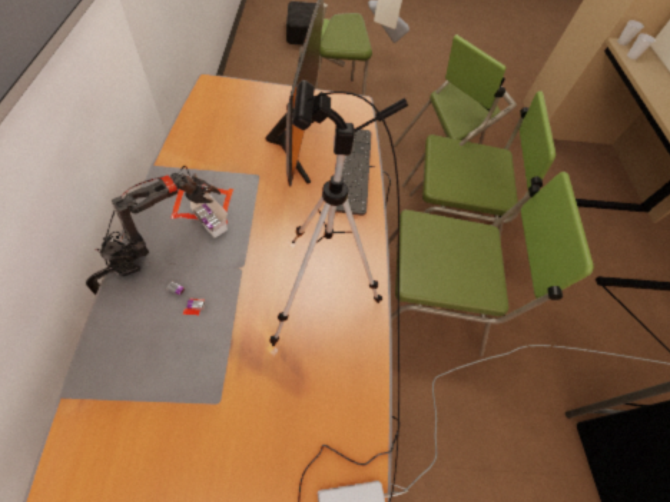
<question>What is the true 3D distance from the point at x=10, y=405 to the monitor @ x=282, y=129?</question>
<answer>The point at x=10, y=405 and the monitor @ x=282, y=129 are 1.17 m apart.</answer>
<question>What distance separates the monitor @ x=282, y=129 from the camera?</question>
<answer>The monitor @ x=282, y=129 lies at roughly 1.43 m from the camera.</answer>
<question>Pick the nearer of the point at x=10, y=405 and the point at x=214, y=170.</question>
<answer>In this photo, of the point at x=10, y=405 and the point at x=214, y=170, the one closer to the camera is the point at x=10, y=405.</answer>
